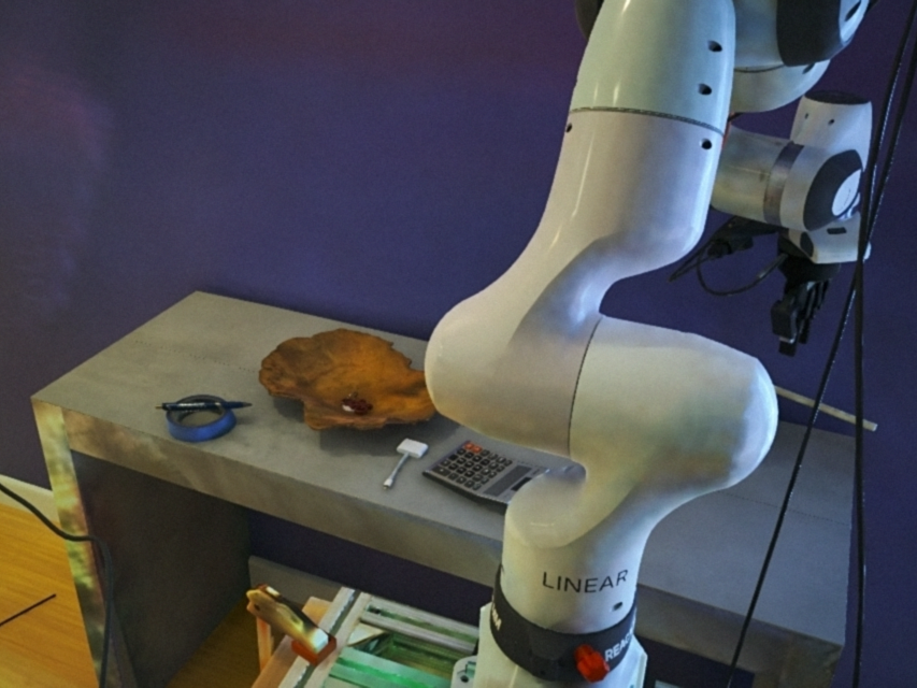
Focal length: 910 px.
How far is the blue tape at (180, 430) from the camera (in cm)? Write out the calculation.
Physical size ~ 9.9 cm
Edges: (167, 426), (235, 424)
Size in pixels = sqrt((235 - 167)**2 + (426 - 424)**2) = 68 px
Distance from the camera = focal length * physical size / size in pixels = 910 * 9.9 / 68 = 132.5 cm
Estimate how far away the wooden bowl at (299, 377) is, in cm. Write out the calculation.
Physical size ~ 24.9 cm
Edges: (266, 389), (422, 370)
Size in pixels = sqrt((422 - 266)**2 + (389 - 370)**2) = 157 px
Distance from the camera = focal length * physical size / size in pixels = 910 * 24.9 / 157 = 144.3 cm
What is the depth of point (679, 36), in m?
0.60
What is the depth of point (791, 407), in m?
1.40
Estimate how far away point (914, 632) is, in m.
1.49
